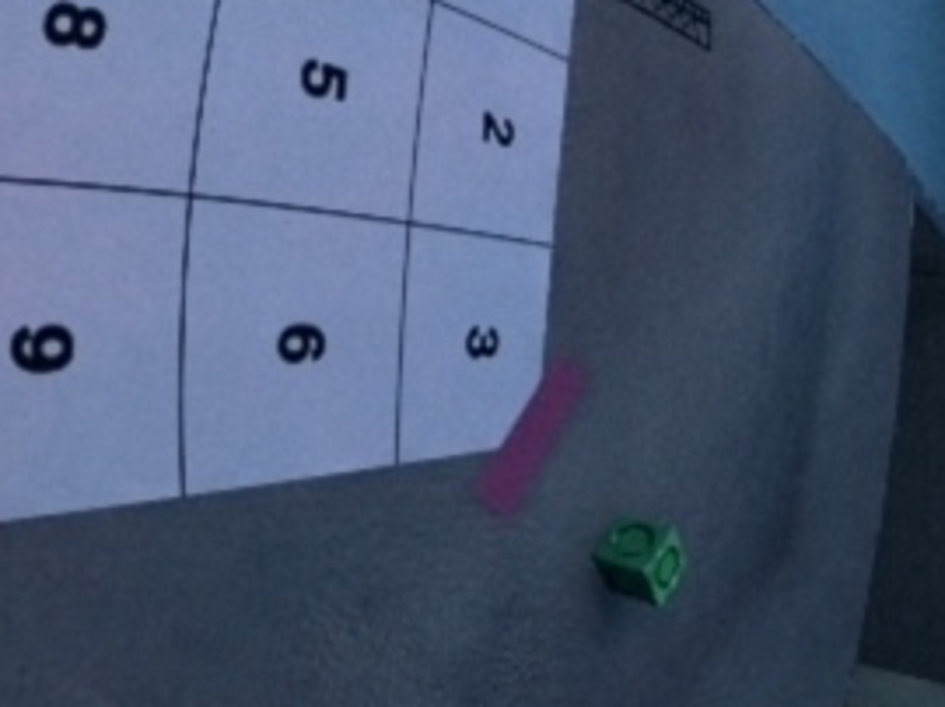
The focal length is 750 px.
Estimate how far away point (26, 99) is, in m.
0.098
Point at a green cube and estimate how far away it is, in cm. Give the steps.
Position in the image: (656, 568)
Edge pixels: (626, 598), (651, 521)
Apparent span = sqrt((651 - 626)**2 + (598 - 521)**2) = 81 px
Real span ~ 2.9 cm
Distance = focal length * real span / apparent span = 750 * 2.9 / 81 = 26.9 cm
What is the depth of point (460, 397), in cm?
19.9
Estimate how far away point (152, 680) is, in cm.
13.2
